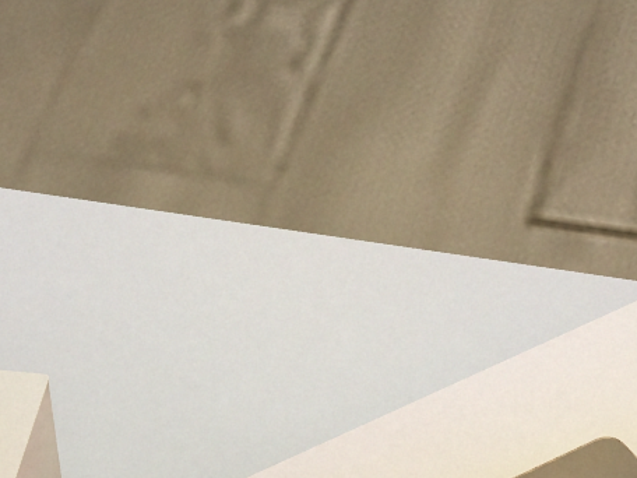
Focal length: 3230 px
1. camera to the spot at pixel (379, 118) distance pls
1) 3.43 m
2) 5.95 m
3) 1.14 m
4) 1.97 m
4) 1.97 m
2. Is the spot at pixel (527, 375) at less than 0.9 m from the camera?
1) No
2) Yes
2) Yes
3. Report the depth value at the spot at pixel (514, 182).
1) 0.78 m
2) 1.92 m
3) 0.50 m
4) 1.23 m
2) 1.92 m
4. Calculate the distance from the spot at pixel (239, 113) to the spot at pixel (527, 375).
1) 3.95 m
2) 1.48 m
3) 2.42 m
2) 1.48 m
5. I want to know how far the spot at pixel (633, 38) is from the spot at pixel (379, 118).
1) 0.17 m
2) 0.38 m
1) 0.17 m
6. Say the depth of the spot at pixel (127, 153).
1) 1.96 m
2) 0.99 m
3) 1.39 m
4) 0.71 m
1) 1.96 m
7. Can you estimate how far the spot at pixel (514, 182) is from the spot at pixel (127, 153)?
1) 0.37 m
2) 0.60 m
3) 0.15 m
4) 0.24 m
4) 0.24 m
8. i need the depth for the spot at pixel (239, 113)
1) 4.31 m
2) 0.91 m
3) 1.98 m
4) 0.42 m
3) 1.98 m
